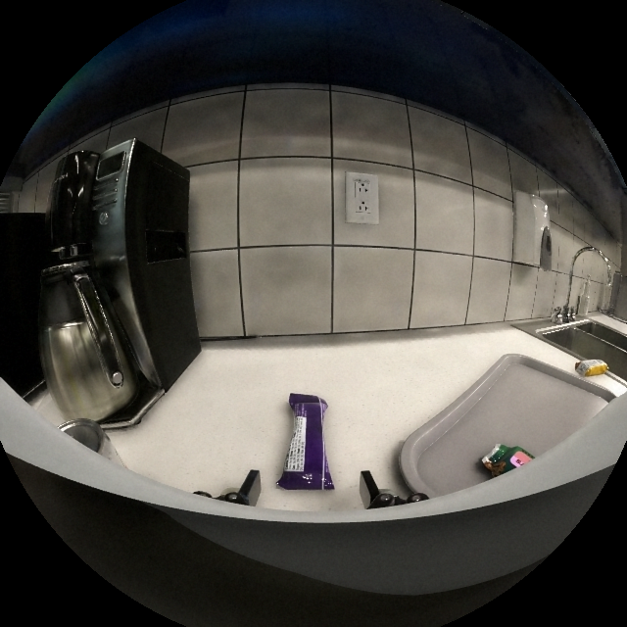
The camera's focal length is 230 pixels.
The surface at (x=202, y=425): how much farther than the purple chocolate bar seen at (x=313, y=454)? 51 mm.
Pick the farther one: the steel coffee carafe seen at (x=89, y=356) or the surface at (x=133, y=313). The surface at (x=133, y=313).
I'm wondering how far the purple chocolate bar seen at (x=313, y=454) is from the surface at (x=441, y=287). 523 mm.
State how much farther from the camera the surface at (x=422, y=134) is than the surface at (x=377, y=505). 326 mm.
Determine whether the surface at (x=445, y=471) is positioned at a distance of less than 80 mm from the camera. No.
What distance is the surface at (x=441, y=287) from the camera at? 541 mm.
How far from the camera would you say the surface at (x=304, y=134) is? 408 mm.
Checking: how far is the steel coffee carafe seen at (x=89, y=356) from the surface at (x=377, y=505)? 312 mm.
